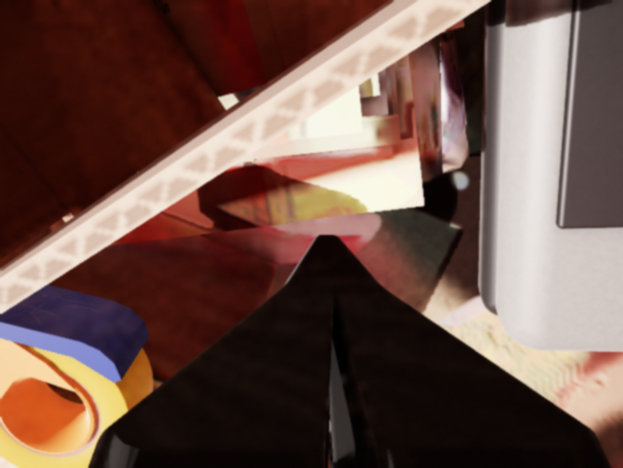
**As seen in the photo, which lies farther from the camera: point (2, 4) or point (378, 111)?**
Point (378, 111).

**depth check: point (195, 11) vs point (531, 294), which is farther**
Point (531, 294).

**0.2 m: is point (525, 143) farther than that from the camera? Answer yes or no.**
Yes.

